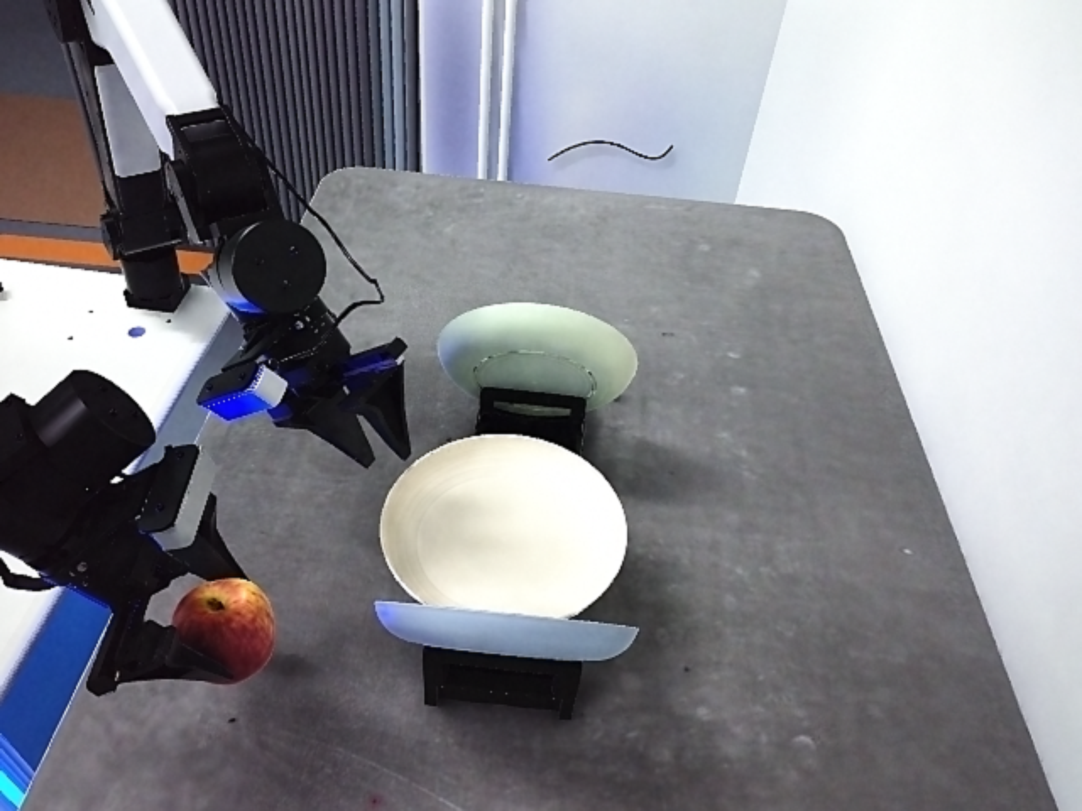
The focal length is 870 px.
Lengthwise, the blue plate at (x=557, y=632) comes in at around 174 mm.
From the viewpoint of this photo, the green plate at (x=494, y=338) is 776 mm away.
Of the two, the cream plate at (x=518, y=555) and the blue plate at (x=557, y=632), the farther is the cream plate.
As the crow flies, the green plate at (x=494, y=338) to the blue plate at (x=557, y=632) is 304 mm.
